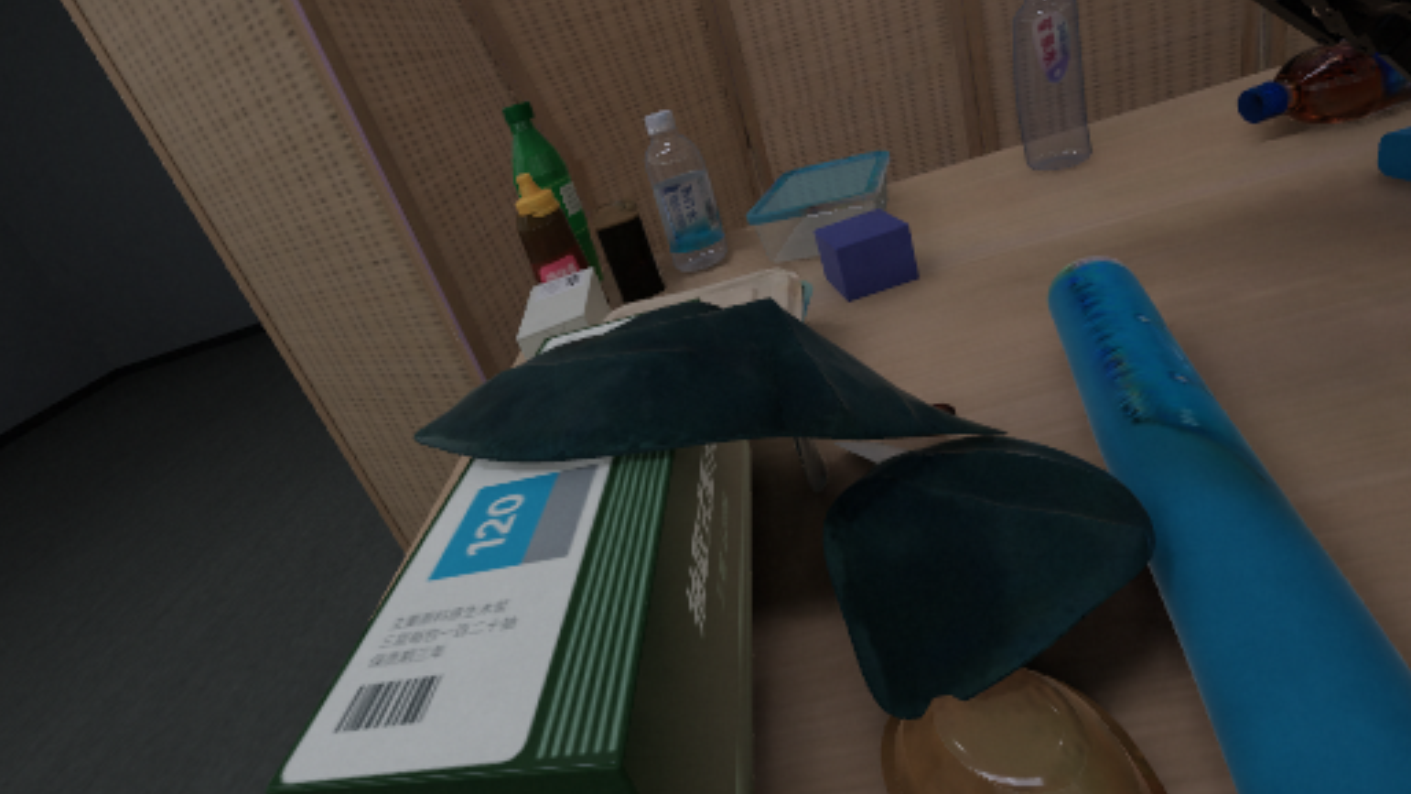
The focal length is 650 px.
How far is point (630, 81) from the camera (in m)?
1.324
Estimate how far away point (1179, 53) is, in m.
1.281
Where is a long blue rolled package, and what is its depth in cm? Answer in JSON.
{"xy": [1302, 696], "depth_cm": 15.0}
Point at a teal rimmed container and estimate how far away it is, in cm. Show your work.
Location: (866, 179)
Edge pixels: (757, 202), (883, 174)
Size in the image = sqrt((883 - 757)^2 + (202 - 174)^2) = 129 px
True size: about 12.2 cm
Depth = focal length * true size / size in the image = 650 * 12.2 / 129 = 61.5 cm
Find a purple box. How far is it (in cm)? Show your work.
Location: (857, 254)
Edge pixels: (824, 268), (911, 239)
Size in the image = sqrt((911 - 824)^2 + (268 - 239)^2) = 92 px
True size: about 7.1 cm
Depth = focal length * true size / size in the image = 650 * 7.1 / 92 = 50.2 cm
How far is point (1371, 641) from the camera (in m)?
0.158
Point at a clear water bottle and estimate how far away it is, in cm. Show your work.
Location: (687, 179)
Edge pixels: (662, 121), (705, 267)
Size in the image = sqrt((705 - 662)^2 + (267 - 121)^2) = 152 px
True size: about 15.4 cm
Depth = focal length * true size / size in the image = 650 * 15.4 / 152 = 65.9 cm
